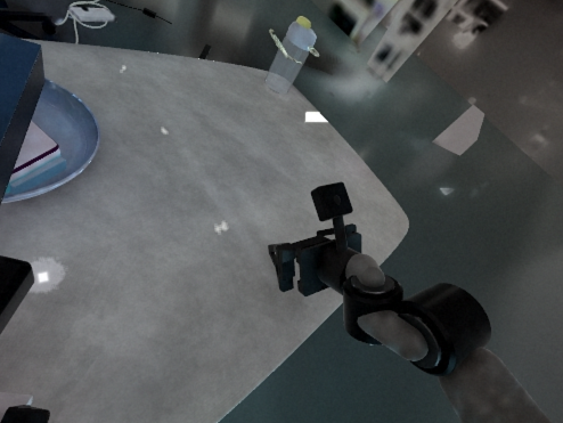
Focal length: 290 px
Find the distance between pixel (361,311) and the camera. Report lengths in centimeters. Answer in JSON. Answer: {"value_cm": 27.3}
camera distance: pixel (484,406) less than the clear water bottle located at (292,56)? Answer in JSON. Answer: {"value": true}
Find the real distance, not the image one, between the black office chair located at (16,30) and pixel (361,311). Report lengths in centimeters. Answer in JSON. Answer: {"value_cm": 191.9}
Which one's nearer, pixel (482,357) or the black office chair located at (16,30)? Answer in JSON. Answer: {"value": "pixel (482,357)"}
Please tell me the depth of pixel (439,302) as seen from the camera. Report lengths in centimeters. Answer in JSON. Answer: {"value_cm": 24.5}
